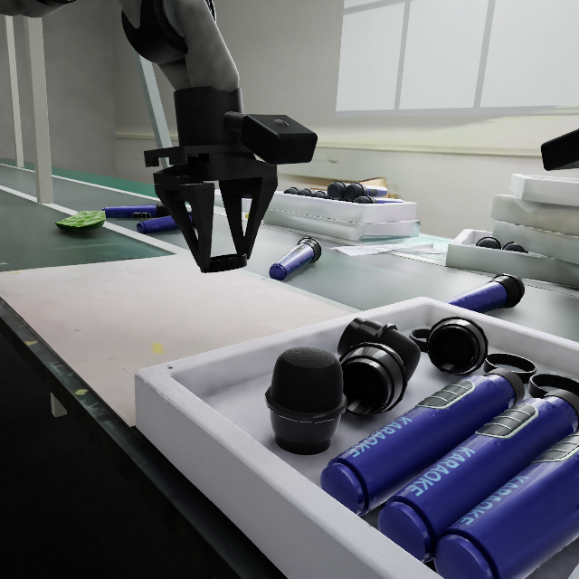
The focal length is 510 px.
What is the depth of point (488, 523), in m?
0.218
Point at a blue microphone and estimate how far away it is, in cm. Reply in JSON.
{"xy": [303, 248], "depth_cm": 92.8}
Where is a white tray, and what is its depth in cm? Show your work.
Pixel: (402, 227)
Edges: (263, 221), (418, 233)
Span in pixels = √((418 - 263)² + (233 - 221)²) = 155 px
True span ≈ 43.9 cm
Distance = focal length · true span / span in pixels = 510 · 43.9 / 155 = 144.4 cm
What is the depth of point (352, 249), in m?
1.141
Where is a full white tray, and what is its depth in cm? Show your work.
Pixel: (368, 200)
Edges: (285, 190), (416, 212)
Span in pixels = √((416 - 285)² + (212 - 190)²) = 133 px
True span ≈ 36.8 cm
Distance = focal length · true span / span in pixels = 510 · 36.8 / 133 = 141.1 cm
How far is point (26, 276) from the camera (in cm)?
74.1
